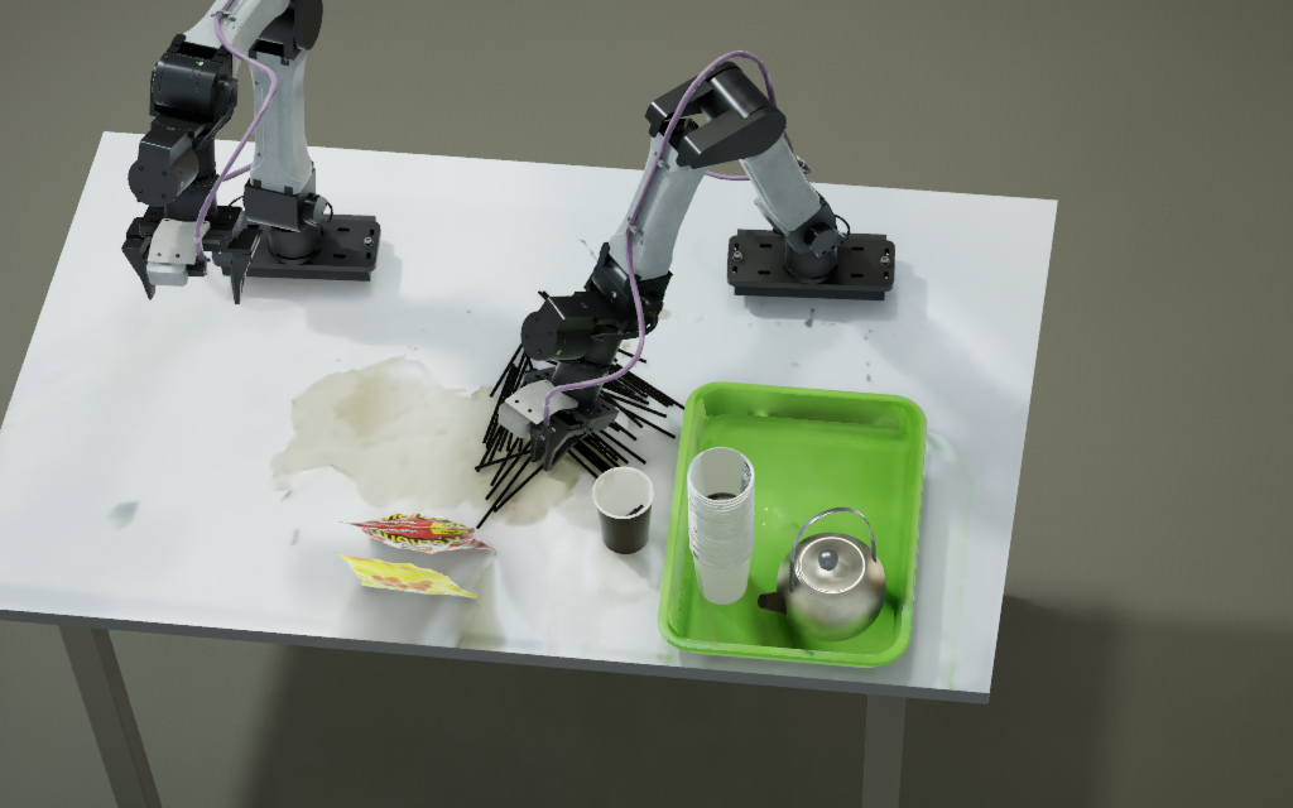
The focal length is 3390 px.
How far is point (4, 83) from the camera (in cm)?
528.3
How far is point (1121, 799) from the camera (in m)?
4.514
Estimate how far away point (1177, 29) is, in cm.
528.0
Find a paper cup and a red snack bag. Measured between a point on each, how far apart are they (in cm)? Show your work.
Paper cup: at (623, 498), depth: about 388.7 cm
Red snack bag: at (428, 537), depth: about 377.8 cm
Offset across the image: about 22.0 cm
Depth offset = 388.7 - 377.8 = 10.9 cm
Total distance = sqrt(offset across the image^2 + depth offset^2) = sqrt(22.0^2 + 10.9^2) = 24.6 cm
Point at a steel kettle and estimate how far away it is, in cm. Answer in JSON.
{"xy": [859, 606], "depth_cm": 374.7}
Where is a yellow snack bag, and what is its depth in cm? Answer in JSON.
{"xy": [393, 577], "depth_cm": 376.8}
